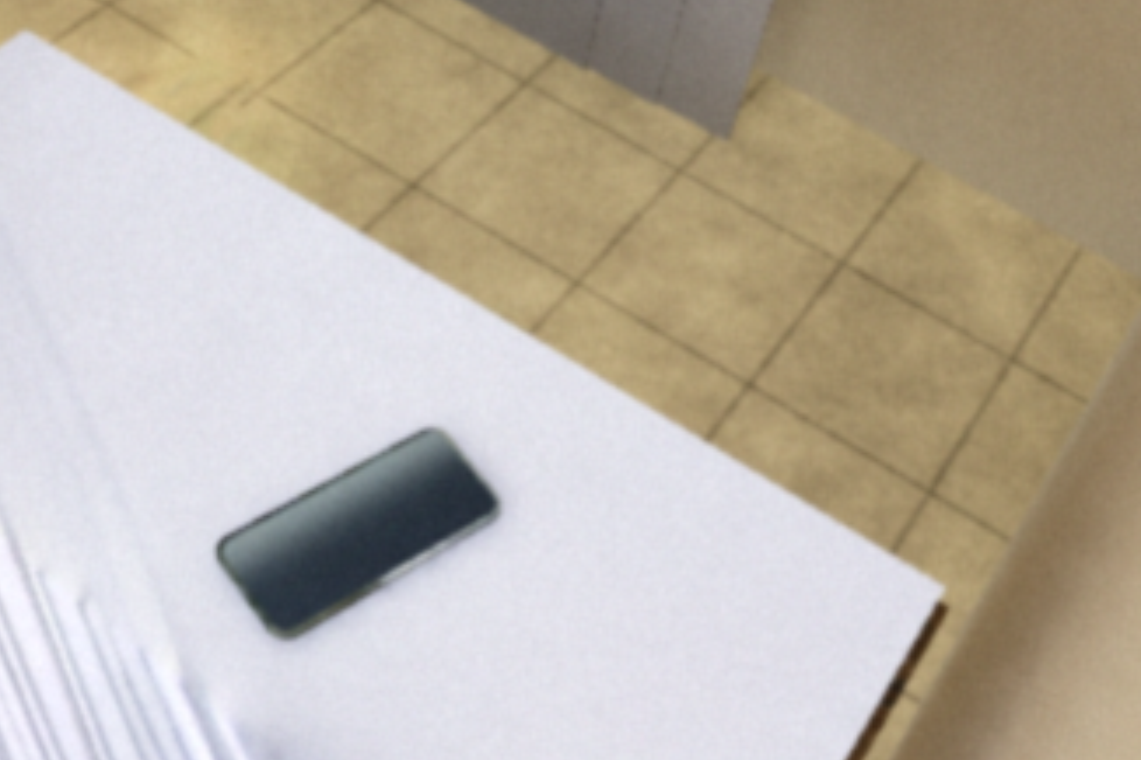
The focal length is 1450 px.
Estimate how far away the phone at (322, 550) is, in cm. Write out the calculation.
True span ≈ 16.8 cm
Edges: (241, 598), (472, 463)
Span in the image = √((472 - 241)² + (598 - 463)²) = 268 px
Depth = focal length × true span / span in the image = 1450 × 16.8 / 268 = 90.9 cm
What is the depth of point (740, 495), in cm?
98.0
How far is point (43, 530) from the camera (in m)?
0.890
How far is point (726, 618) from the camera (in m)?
0.926
